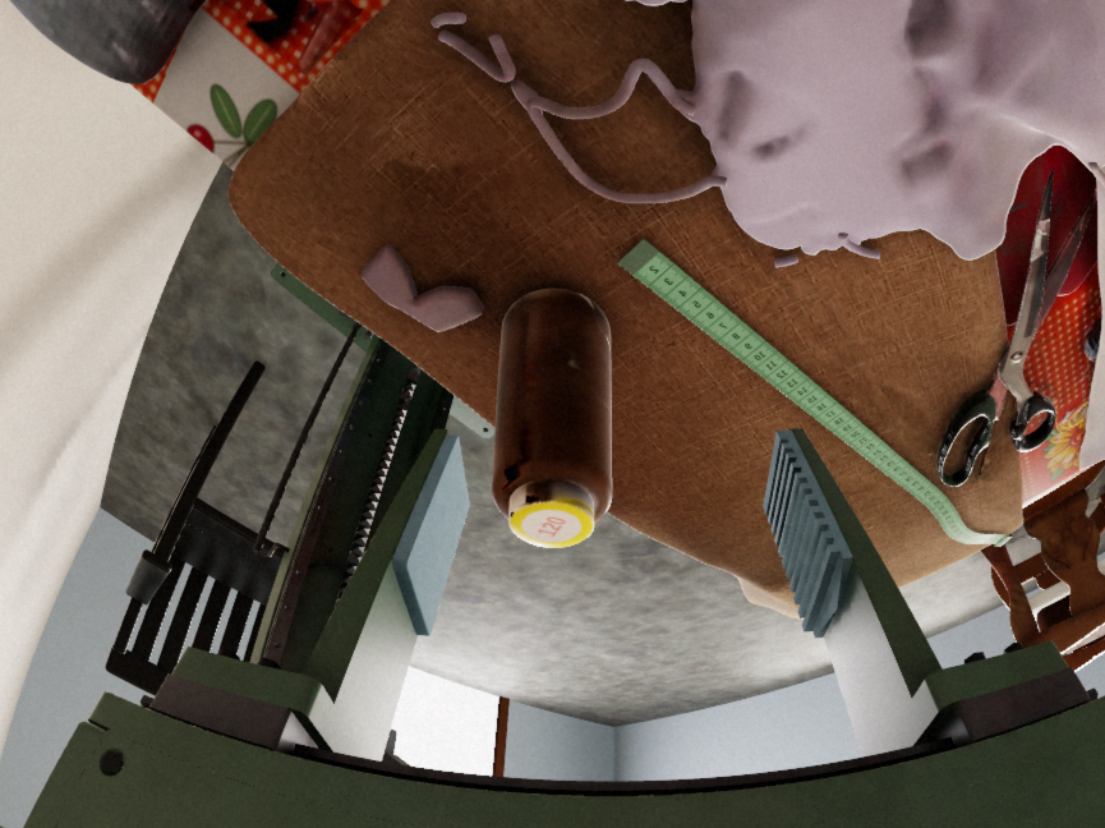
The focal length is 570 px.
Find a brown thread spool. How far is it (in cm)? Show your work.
Pixel: (548, 344)
Edges: (495, 417), (611, 417)
Apparent span = 611 - 495 = 116 px
Physical span ~ 4.8 cm
Depth = focal length * physical span / apparent span = 570 * 4.8 / 116 = 23.6 cm
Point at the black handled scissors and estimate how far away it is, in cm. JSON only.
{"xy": [1041, 303], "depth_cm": 26.1}
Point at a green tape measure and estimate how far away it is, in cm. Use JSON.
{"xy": [762, 354], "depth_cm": 30.2}
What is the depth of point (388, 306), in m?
0.277
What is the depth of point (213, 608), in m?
1.198
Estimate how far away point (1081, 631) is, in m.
1.165
